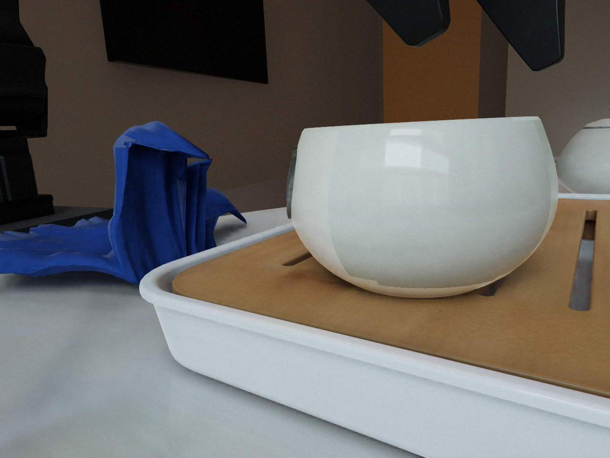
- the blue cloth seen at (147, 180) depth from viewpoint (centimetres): 18.5
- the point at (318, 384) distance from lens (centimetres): 9.1
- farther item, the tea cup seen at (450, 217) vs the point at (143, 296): point at (143, 296)
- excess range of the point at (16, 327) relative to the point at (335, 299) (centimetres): 5.3
